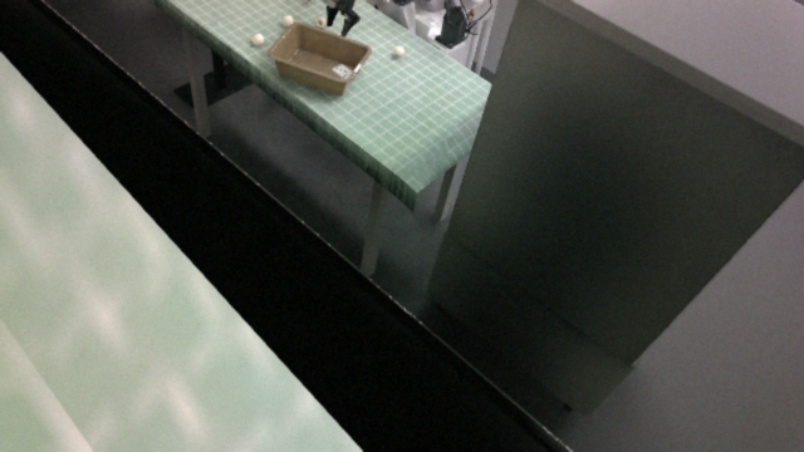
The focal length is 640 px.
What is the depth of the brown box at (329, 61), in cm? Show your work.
Real size ≈ 31.4 cm
Opposite edges: (274, 42), (359, 72)
Size in pixels = √((359 - 274)² + (72 - 42)²) = 90 px
Depth = focal length × real size / size in pixels = 640 × 31.4 / 90 = 223.3 cm
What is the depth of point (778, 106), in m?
1.260
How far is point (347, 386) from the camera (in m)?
2.303
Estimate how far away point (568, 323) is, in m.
2.018
